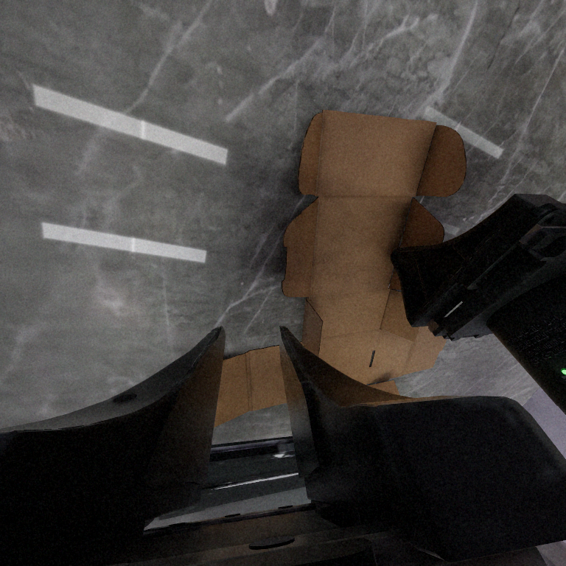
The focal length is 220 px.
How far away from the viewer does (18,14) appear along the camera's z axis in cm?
11.2

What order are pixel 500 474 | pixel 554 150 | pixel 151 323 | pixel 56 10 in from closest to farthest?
1. pixel 500 474
2. pixel 56 10
3. pixel 151 323
4. pixel 554 150

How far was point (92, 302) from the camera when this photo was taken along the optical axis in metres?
0.182

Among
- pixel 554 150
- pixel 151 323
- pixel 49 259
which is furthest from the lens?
pixel 554 150

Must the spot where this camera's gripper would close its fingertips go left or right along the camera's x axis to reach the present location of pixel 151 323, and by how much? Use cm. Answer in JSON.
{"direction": "left", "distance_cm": 10.0}

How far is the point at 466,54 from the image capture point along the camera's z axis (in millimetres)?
175

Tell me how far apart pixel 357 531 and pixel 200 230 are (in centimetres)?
18.5

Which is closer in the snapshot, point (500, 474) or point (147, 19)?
point (500, 474)

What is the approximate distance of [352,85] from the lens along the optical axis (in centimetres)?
16.4

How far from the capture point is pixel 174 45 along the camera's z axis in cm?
13.1

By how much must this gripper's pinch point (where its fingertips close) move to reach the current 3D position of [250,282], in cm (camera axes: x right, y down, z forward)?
(-1.1, -2.4, 7.6)

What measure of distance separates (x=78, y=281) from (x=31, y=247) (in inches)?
1.35

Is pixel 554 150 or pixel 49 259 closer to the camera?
pixel 49 259

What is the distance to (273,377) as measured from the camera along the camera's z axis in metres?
0.272

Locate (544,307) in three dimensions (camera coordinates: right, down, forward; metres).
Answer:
(0.126, 0.012, 0.106)

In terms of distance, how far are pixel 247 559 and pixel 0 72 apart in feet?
0.742

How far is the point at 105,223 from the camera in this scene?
0.527 ft

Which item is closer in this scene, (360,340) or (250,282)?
(250,282)

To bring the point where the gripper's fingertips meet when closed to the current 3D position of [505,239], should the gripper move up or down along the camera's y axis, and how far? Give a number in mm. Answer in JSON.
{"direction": "up", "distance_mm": 45}

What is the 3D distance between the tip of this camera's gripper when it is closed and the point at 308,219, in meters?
0.104

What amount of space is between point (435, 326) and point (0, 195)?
0.297 m

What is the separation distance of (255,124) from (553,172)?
13.40 inches

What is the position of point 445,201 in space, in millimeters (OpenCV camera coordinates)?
(169, -85, 230)

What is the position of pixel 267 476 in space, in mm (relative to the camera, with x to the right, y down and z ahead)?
(-25, 323, 370)

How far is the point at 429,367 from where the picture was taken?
355 mm

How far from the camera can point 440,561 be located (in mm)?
25

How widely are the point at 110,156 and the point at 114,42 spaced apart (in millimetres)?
59
